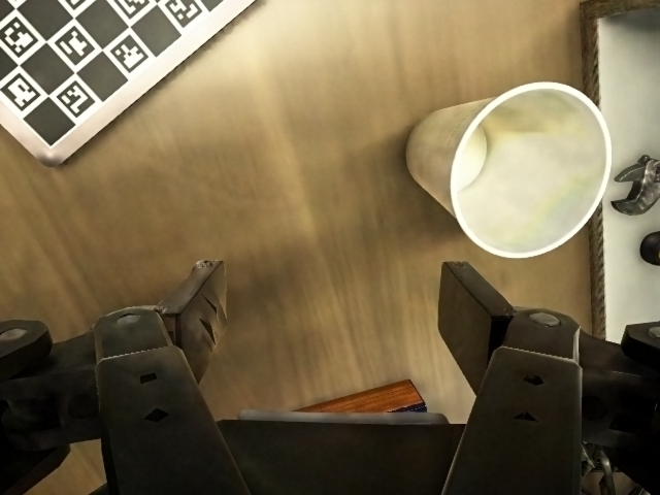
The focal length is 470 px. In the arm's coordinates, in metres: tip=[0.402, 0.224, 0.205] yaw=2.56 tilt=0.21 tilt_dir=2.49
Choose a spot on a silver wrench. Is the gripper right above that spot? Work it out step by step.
Silver wrench: at (647, 171)
Where the gripper would land: (273, 176)
Error right in the picture ≈ 0.275 m
Error up in the picture ≈ -0.001 m
Picture right, in the arm's axes = (cos(yaw), sin(yaw)) = (cos(2.56), sin(2.56)) = (-0.836, 0.549)
Picture up, in the arm's axes = (-sin(yaw), cos(yaw)) = (-0.549, -0.836)
Move = error right × picture right + error up × picture up = 0.275 × (-0.836, 0.549) + (-0.001) × (-0.549, -0.836) = (-0.229, 0.152) m
New position = tip + move = (0.402, 0.224) + (-0.229, 0.152) = (0.173, 0.376) m
Distance to move = √((-0.229)² + 0.152²) = 0.275 m
Lined up (within 0.02 m)? 0.275 ≥ 0.02, so no
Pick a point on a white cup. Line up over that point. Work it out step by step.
White cup: at (536, 140)
Where the gripper would land: (273, 176)
Error right in the picture ≈ 0.157 m
Error up in the picture ≈ 0.027 m
Picture right, in the arm's axes = (cos(yaw), sin(yaw)) = (cos(2.56), sin(2.56)) = (-0.836, 0.549)
Picture up, in the arm's axes = (-sin(yaw), cos(yaw)) = (-0.549, -0.836)
Move = error right × picture right + error up × picture up = 0.157 × (-0.836, 0.549) + 0.027 × (-0.549, -0.836) = (-0.146, 0.064) m
New position = tip + move = (0.402, 0.224) + (-0.146, 0.064) = (0.256, 0.288) m
Distance to move = √((-0.146)² + 0.064²) = 0.159 m
Already lined up (within 0.02 m)? 0.159 ≥ 0.02, so no
